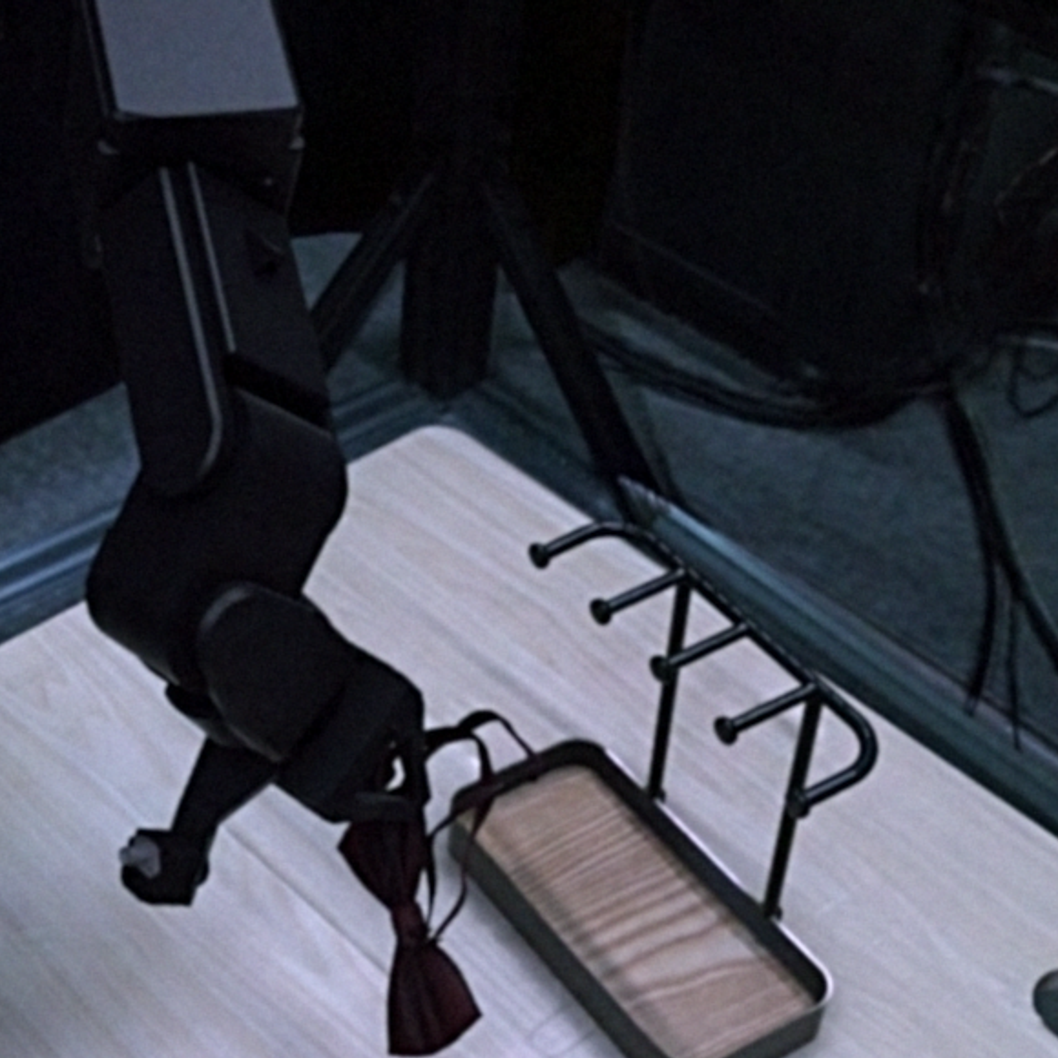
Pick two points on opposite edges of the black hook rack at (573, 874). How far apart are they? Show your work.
Real span: about 22.8 cm
Edge pixels: (624, 1055), (715, 587)
Apparent span = sqrt((715 - 624)^2 + (1055 - 587)^2) = 477 px
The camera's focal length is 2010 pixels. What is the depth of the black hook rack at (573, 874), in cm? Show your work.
Depth = focal length * real span / apparent span = 2010 * 22.8 / 477 = 96.1 cm
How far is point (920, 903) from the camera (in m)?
1.031
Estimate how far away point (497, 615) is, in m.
1.193
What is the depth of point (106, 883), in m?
1.042
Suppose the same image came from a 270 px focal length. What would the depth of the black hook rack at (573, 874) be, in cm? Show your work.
Depth = focal length * real span / apparent span = 270 * 22.8 / 477 = 12.9 cm
